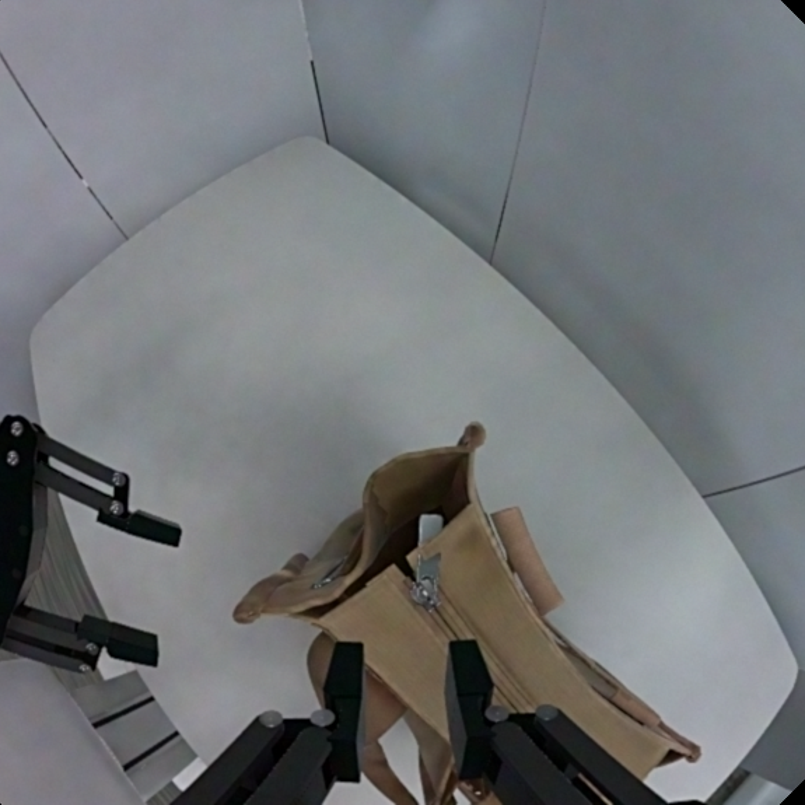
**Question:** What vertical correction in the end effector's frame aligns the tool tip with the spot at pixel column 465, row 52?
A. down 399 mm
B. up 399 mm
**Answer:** B. up 399 mm

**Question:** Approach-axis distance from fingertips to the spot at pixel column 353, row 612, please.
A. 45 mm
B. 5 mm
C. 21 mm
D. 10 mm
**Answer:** A. 45 mm

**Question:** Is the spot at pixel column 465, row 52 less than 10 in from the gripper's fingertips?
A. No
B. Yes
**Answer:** A. No

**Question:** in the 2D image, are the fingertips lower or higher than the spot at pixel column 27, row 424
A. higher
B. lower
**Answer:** B. lower

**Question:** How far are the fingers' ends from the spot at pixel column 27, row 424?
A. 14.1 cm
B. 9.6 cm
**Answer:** A. 14.1 cm

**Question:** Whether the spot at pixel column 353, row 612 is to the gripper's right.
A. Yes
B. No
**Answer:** B. No

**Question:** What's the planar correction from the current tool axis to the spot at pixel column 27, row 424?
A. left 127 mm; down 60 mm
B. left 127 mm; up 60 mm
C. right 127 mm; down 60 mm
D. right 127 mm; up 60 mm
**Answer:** B. left 127 mm; up 60 mm

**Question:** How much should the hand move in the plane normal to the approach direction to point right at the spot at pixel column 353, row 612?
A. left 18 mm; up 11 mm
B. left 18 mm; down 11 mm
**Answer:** B. left 18 mm; down 11 mm

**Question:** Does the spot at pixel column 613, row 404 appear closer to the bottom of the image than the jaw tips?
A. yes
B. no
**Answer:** B. no

